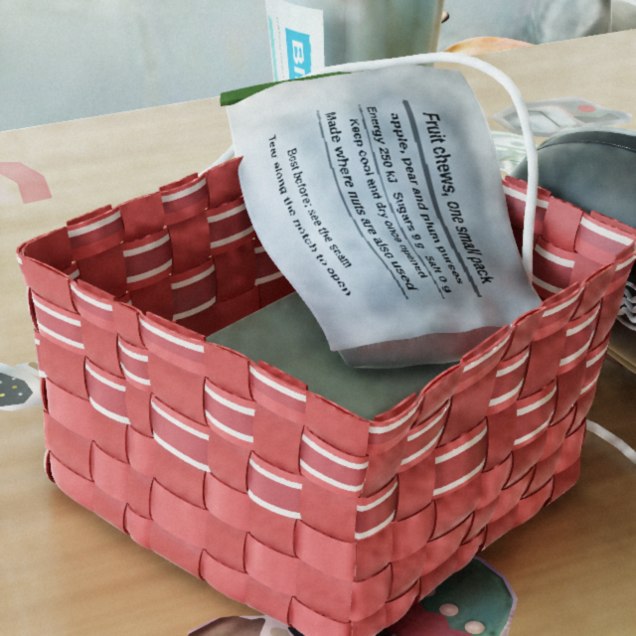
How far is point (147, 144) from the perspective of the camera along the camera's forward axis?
2.402 feet

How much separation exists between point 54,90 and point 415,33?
1.00m

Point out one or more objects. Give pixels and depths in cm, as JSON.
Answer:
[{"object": "white cable", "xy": [529, 222], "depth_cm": 48.4}, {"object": "red basket", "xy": [329, 534], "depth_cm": 41.7}, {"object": "grey packet", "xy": [346, 170], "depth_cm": 49.6}]

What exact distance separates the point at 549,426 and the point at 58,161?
1.077 feet

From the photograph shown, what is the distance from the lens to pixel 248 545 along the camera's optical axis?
0.44 metres

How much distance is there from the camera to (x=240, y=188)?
0.51 m

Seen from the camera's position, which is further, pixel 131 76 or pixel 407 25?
pixel 131 76

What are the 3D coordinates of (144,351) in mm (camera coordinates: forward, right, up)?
(433, -47, -9)

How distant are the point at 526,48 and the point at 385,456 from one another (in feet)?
1.60

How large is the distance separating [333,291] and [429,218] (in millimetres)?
39

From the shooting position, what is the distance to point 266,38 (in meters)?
1.68

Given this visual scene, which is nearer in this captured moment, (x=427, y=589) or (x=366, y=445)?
(x=366, y=445)

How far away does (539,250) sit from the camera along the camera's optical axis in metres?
0.49

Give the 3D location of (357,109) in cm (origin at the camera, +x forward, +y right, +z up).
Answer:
(50.9, 1.2, 6.6)

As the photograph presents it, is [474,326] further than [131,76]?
No

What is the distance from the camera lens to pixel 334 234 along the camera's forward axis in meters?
0.48

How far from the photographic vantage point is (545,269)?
490 millimetres

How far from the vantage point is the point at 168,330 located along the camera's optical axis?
0.42m
